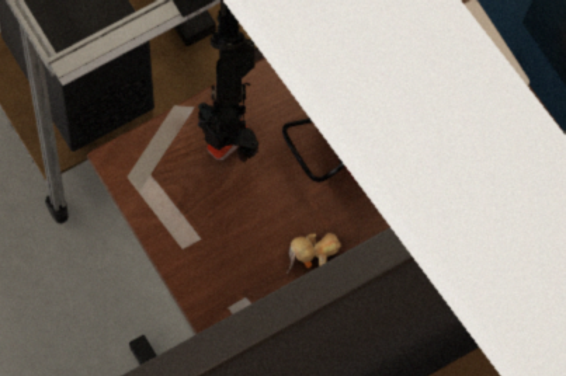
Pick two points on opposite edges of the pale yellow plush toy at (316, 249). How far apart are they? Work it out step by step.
Physical size: about 7.3 cm
Opposite edges: (289, 255), (341, 244)
Apparent size = sqrt((341 - 289)^2 + (255 - 244)^2) = 53 px
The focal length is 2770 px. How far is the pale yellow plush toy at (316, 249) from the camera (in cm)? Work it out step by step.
Depth = focal length * physical size / apparent size = 2770 * 7.3 / 53 = 381.5 cm
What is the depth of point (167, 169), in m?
3.920
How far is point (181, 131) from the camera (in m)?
3.941
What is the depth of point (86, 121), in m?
4.518
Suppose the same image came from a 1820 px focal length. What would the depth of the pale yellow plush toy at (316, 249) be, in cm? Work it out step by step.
Depth = focal length * physical size / apparent size = 1820 * 7.3 / 53 = 250.7 cm
